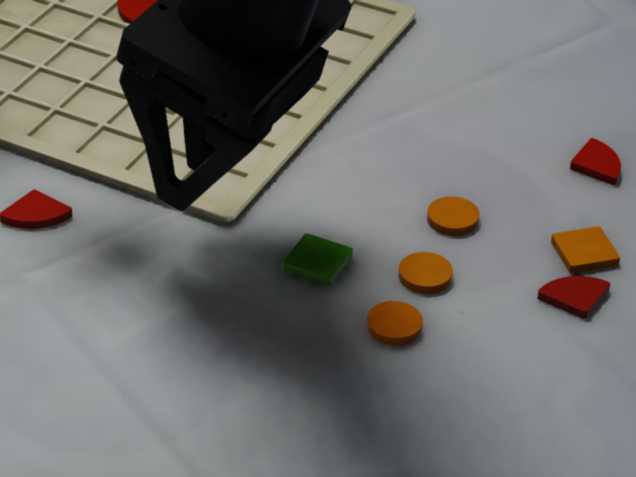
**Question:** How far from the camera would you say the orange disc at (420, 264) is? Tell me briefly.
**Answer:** Maybe 85.8 cm.

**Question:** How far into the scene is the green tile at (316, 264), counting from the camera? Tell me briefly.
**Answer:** 85.6 cm or so.

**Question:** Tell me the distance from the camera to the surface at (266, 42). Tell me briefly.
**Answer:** It's 75.5 cm away.

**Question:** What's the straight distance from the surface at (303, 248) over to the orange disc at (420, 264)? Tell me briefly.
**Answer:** 5.6 cm or so.

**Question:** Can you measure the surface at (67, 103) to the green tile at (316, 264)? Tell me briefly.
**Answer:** Close to 18.6 cm.

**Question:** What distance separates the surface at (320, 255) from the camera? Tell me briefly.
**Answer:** Maybe 86.1 cm.

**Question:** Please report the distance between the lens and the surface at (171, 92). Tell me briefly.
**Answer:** Roughly 77.1 cm.

